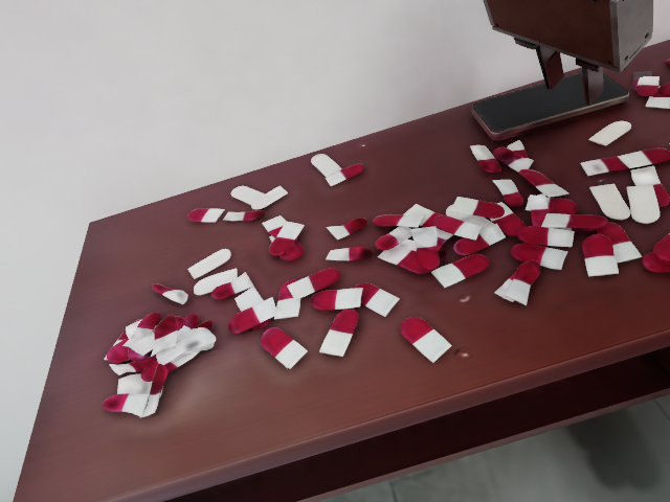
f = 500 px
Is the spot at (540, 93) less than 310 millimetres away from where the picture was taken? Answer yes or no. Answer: no
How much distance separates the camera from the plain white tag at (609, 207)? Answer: The depth is 485 millimetres.
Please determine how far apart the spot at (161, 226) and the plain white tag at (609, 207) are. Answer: 512 millimetres
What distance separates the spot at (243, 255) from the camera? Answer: Looks like 564 millimetres.
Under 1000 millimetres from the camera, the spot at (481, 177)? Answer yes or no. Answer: yes
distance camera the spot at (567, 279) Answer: 442 millimetres, roughly.
